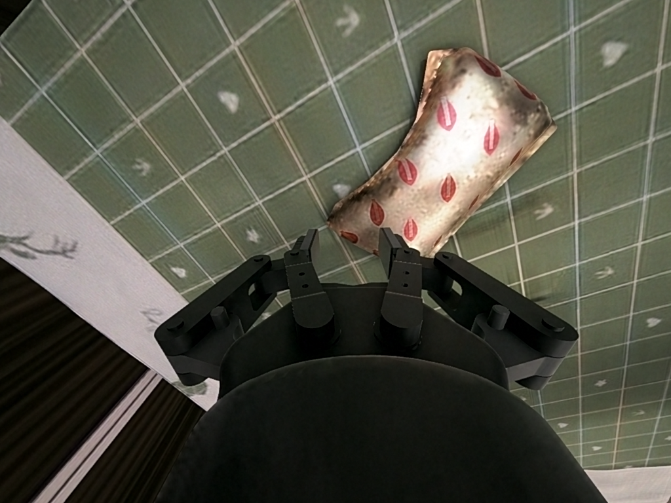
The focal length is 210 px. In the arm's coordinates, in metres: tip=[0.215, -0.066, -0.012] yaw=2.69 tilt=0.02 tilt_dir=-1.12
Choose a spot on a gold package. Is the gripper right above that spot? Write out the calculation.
Gold package: pixel (487, 116)
Spot straight below the gripper: (348, 229)
Gap right in the image ≈ 0.091 m
Gap up in the image ≈ 0.079 m
Image right, in the arm's axes = (cos(yaw), sin(yaw)) = (cos(2.69), sin(2.69)) = (-0.900, 0.436)
Image up, in the arm's axes = (-sin(yaw), cos(yaw)) = (-0.436, -0.900)
Move = gap right * image right + gap up * image up = 0.091 * (-0.900, 0.436) + 0.079 * (-0.436, -0.900) = (-0.116, -0.031) m
Goal = tip + move = (0.215, -0.066) + (-0.116, -0.031) = (0.099, -0.097) m
Length of the move = sqrt((-0.116)^2 + (-0.031)^2) = 0.120 m
Lined up (within 0.02 m)? 0.120 >= 0.02, so no
